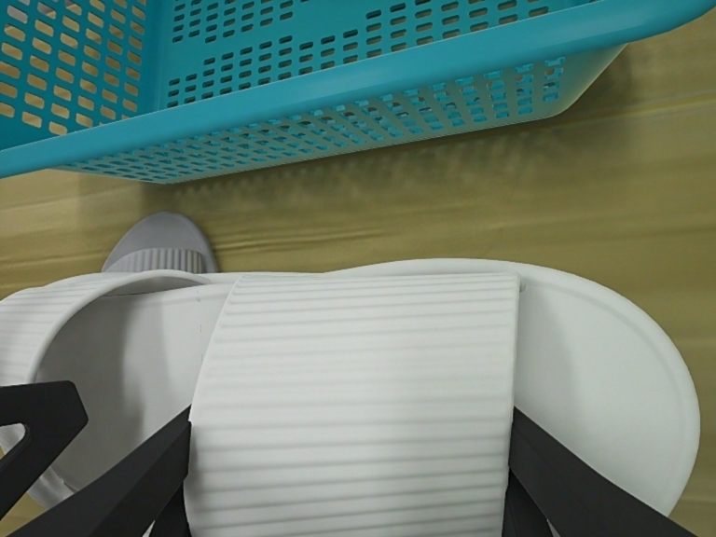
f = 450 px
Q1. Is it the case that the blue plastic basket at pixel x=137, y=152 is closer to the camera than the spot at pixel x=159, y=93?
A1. Yep

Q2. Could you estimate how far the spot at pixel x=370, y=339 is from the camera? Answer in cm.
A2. 9.5 centimetres

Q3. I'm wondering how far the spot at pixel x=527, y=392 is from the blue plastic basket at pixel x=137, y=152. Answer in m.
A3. 0.212 metres

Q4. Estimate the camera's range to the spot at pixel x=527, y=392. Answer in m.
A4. 0.120 metres

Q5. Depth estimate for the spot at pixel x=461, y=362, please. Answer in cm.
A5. 9.1 centimetres

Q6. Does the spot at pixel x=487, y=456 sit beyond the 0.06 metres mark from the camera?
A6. Yep

